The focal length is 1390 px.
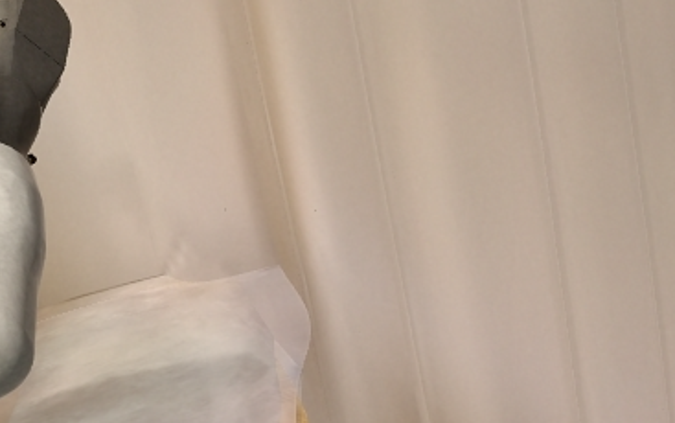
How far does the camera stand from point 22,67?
1.052 m

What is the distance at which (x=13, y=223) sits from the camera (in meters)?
0.907

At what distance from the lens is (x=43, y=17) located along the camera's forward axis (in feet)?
3.579

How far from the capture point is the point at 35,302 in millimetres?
895

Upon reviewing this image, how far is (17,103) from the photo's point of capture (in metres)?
1.030

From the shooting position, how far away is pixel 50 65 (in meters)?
1.076

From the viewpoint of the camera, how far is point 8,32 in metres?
1.058

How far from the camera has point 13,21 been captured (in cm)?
106.6
